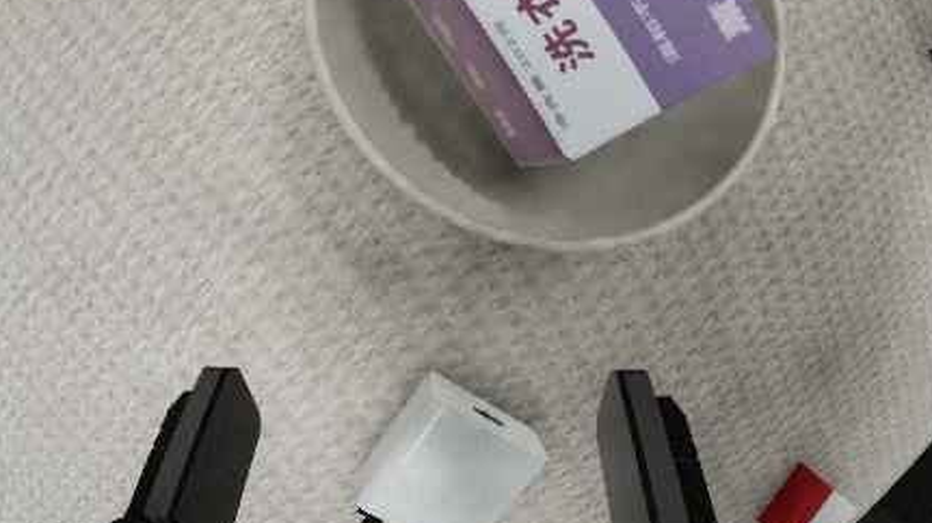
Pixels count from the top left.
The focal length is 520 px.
What's the along-axis gap between the gripper tips and the purple soap package? around 0.039 m
Must the end effector translate rightward to align with the purple soap package? Yes or no? yes
So if I just push forward from here, do I pass within 0.03 m of the white charger? Yes or no? no
fingertips to the white charger, forward component along the approach axis only? around 0.022 m
You're trying to reach the spot at 362,483. Move left or right? left
